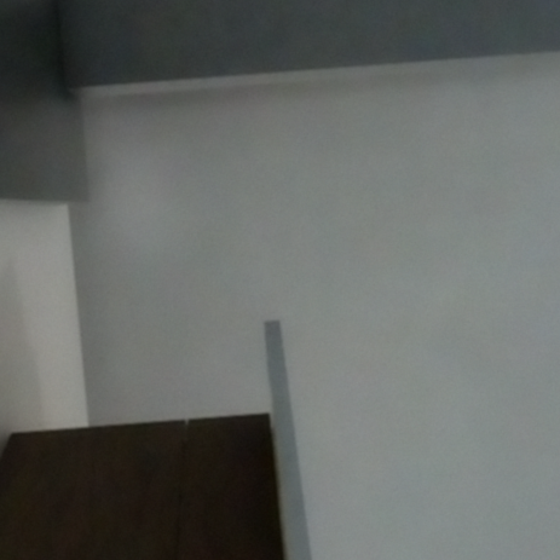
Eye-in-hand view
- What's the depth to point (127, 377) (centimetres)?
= 40.5
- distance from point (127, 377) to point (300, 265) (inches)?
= 3.1
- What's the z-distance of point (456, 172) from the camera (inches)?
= 15.7
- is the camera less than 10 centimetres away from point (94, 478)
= no
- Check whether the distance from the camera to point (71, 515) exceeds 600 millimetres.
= no
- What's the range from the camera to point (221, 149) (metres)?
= 0.395
